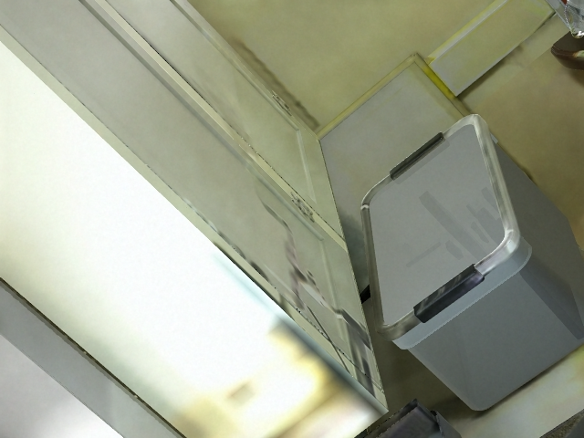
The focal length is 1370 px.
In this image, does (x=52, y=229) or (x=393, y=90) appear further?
(x=393, y=90)

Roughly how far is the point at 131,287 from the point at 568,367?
0.83 metres

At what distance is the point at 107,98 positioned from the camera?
180.0 centimetres

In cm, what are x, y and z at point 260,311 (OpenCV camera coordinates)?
(-4.1, 12.0, 178.5)

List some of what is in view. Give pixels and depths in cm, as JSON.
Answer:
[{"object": "grey storage box", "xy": [447, 268], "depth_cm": 216.5}]

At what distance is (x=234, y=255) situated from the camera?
1775mm

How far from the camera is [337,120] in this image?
2700mm

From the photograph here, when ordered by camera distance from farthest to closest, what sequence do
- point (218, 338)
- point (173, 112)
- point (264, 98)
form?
point (264, 98) → point (173, 112) → point (218, 338)

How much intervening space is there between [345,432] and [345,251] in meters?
0.46

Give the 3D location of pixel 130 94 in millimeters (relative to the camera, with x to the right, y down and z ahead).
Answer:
(-224, -172, 1895)

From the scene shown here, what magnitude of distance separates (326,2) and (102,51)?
769 mm

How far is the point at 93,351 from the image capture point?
5.877ft

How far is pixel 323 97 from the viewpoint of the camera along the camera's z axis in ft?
8.80

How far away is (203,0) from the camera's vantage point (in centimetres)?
257.6

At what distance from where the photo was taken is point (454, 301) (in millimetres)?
2120

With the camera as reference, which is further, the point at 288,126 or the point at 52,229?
the point at 288,126

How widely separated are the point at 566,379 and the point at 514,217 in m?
0.29

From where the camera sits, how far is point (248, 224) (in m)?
1.94
